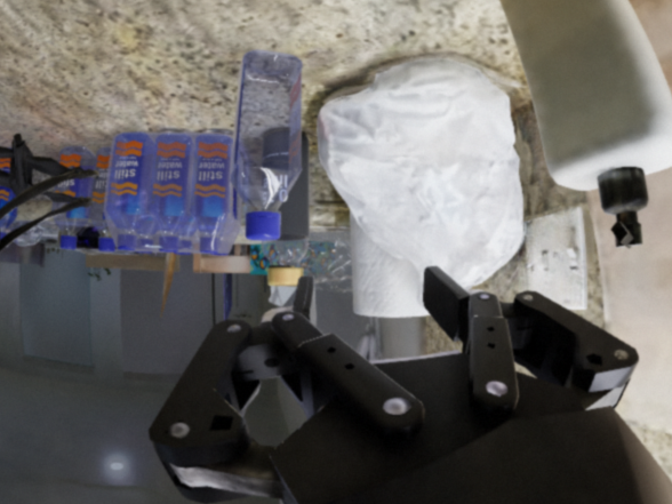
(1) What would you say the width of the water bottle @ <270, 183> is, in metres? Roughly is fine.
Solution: 0.06m
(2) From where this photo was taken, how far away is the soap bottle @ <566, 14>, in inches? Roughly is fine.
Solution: 4in
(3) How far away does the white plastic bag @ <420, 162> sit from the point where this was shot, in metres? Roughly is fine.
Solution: 0.31m
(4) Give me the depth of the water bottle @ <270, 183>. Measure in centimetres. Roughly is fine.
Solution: 28cm
